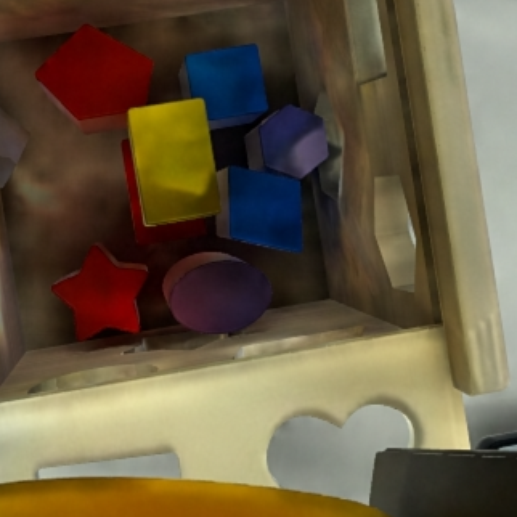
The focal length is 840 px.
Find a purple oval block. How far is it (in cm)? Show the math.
Pixel: (223, 283)
Endpoints: (163, 293), (271, 293)
Span in pixels = 271 - 163 = 108 px
Actual span ≈ 3.8 cm
Distance from the camera = focal length · actual span / span in pixels = 840 · 3.8 / 108 = 29.6 cm
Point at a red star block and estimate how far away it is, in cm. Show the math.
Pixel: (100, 307)
Endpoints: (59, 297), (144, 282)
Span in pixels = √((144 - 59)² + (297 - 282)²) = 86 px
Actual span ≈ 2.9 cm
Distance from the camera = focal length · actual span / span in pixels = 840 · 2.9 / 86 = 28.3 cm
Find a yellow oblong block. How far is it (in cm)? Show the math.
Pixel: (175, 166)
Endpoints: (164, 103), (183, 219)
Span in pixels = √((183 - 164)² + (219 - 103)²) = 118 px
Actual span ≈ 3.5 cm
Distance from the camera = focal length · actual span / span in pixels = 840 · 3.5 / 118 = 24.9 cm
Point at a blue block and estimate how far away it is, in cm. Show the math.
Pixel: (270, 223)
Endpoints: (259, 171), (259, 245)
Span in pixels = 245 - 171 = 74 px
Actual span ≈ 2.5 cm
Distance from the camera = focal length · actual span / span in pixels = 840 · 2.5 / 74 = 28.4 cm
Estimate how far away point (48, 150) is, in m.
0.323
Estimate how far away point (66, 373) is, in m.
0.261
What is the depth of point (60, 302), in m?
0.324
